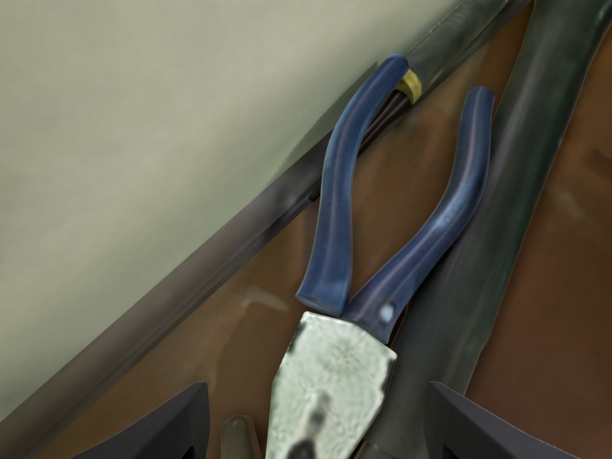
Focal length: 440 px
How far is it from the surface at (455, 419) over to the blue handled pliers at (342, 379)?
2.4 inches
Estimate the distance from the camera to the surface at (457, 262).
6.5 inches
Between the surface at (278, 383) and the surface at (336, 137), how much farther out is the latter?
1.6 inches
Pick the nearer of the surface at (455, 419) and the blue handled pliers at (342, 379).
The surface at (455, 419)
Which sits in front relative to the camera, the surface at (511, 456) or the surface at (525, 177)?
The surface at (511, 456)
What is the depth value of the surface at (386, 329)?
6.0 inches
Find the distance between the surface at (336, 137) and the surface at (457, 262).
2.8 inches
